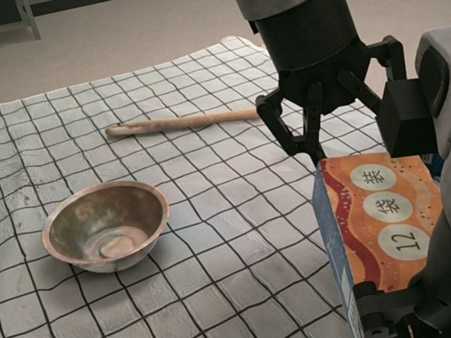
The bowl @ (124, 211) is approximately 12.9 cm in width.
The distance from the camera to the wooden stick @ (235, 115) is 75.0 cm.
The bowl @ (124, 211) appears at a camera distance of 58.5 cm.
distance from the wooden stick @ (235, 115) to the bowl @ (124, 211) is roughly 24.8 cm
